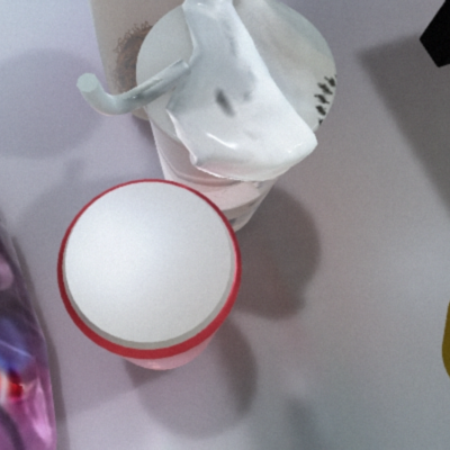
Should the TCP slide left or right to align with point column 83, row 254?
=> left
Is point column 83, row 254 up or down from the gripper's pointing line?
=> down
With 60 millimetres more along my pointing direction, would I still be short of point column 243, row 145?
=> yes
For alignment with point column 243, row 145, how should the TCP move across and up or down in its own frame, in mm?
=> right: 22 millimetres, then up: 23 millimetres
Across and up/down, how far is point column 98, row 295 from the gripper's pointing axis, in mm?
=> left: 29 millimetres, then down: 26 millimetres
